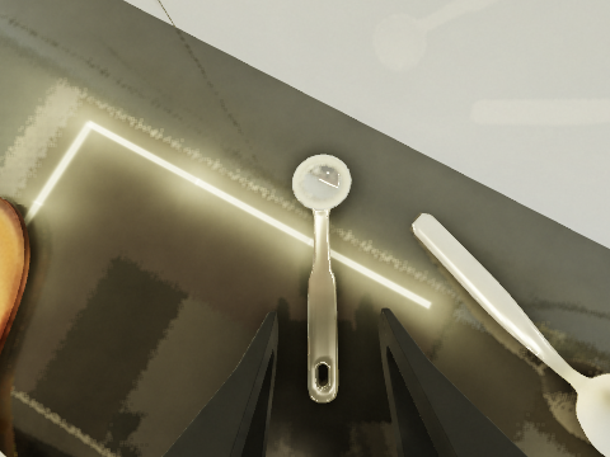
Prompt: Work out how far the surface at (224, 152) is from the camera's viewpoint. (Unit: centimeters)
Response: 15.0 centimeters

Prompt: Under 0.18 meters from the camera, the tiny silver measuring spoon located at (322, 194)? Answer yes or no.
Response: yes

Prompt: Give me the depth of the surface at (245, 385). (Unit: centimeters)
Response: 8.5 centimeters

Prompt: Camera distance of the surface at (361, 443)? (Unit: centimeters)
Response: 13.5 centimeters

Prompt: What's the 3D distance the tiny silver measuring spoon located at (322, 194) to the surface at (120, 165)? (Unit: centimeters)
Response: 11.0 centimeters

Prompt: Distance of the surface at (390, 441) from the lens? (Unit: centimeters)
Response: 13.4 centimeters

